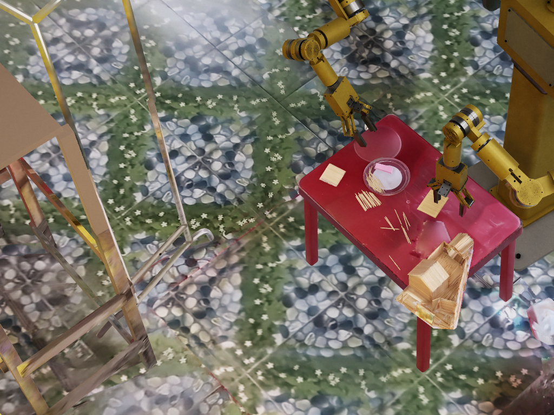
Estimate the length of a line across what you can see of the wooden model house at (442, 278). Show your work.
Actual size ≈ 18.1 cm
Edge pixels: (409, 271), (465, 283)
Apparent size = √((465 − 409)² + (283 − 271)²) = 57 px
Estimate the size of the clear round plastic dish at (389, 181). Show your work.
Actual size ≈ 14.9 cm
Edge pixels: (363, 176), (409, 176)
Apparent size = 409 − 363 = 46 px
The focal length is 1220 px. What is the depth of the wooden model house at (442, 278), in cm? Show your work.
Distance from the camera = focal length × actual size / apparent size = 1220 × 18.1 / 57 = 387.4 cm
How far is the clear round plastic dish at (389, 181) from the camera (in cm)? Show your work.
Distance from the camera = focal length × actual size / apparent size = 1220 × 14.9 / 46 = 395.2 cm
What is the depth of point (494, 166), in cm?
336.1
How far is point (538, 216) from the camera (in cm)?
429.9
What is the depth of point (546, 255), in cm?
424.0
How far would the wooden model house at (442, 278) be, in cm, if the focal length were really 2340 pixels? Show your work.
Distance from the camera = focal length × actual size / apparent size = 2340 × 18.1 / 57 = 743.1 cm
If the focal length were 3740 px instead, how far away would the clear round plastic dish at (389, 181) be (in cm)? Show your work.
Distance from the camera = focal length × actual size / apparent size = 3740 × 14.9 / 46 = 1211.4 cm
